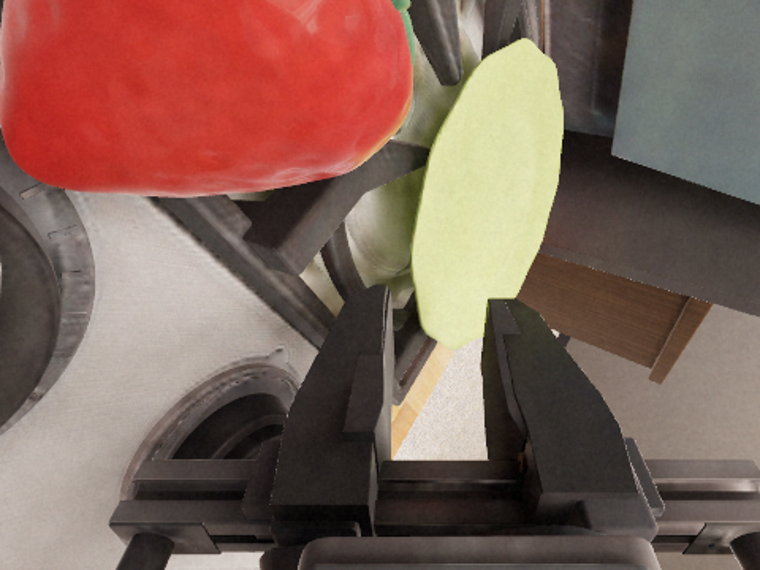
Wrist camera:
Q1. Is the tool tip closer to the spot at pixel x=580, y=195 or the spot at pixel x=499, y=106?
A1. spot at pixel x=499, y=106

Q2. how far do I still have to push forward to be even with the yellow green plate at x=483, y=157
[inches] Roughly is fine. Number only.
A2. 2

Q3. Relative to the hand, does the yellow green plate at x=483, y=157 fall on the left or right?
A3. right

